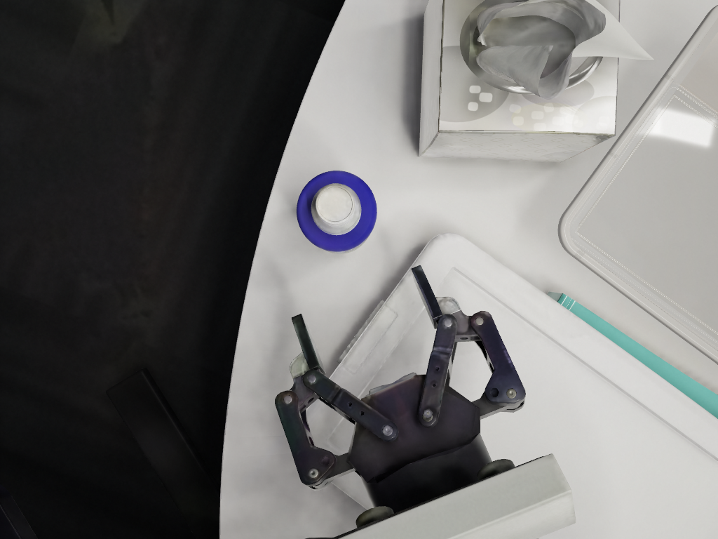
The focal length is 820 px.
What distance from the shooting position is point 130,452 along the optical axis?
1.37 m

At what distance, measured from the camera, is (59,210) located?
1.36 metres

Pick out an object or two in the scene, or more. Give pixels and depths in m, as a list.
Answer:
- tissue (525, 71): 0.445 m

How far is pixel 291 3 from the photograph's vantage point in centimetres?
136.2

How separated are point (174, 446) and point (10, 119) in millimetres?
601

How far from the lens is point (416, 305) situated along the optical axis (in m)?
0.60

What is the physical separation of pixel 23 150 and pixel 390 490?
111.9 centimetres

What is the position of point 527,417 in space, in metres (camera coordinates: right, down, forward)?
(0.124, 0.109, 0.605)

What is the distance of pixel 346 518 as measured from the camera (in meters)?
0.65

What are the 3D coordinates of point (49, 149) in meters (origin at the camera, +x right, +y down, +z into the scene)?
(-0.512, -0.199, 1.363)

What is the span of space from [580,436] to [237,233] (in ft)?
2.84

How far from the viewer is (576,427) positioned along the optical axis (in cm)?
60.4

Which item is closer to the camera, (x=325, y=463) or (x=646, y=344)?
(x=325, y=463)

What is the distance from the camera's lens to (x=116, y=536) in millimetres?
1372

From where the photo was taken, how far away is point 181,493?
1290 mm

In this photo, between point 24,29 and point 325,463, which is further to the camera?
point 24,29

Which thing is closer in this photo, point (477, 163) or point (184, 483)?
point (477, 163)

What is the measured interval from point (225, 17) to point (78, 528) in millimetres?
883
